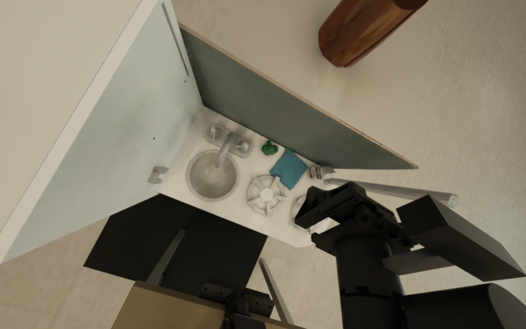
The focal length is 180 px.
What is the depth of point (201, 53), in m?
0.28
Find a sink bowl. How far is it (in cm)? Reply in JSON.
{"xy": [208, 182], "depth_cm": 59.1}
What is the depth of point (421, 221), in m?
0.12
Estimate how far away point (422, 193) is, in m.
0.33
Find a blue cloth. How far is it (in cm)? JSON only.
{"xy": [292, 172], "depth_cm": 59.7}
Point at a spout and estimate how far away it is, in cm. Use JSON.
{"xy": [229, 141], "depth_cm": 39.8}
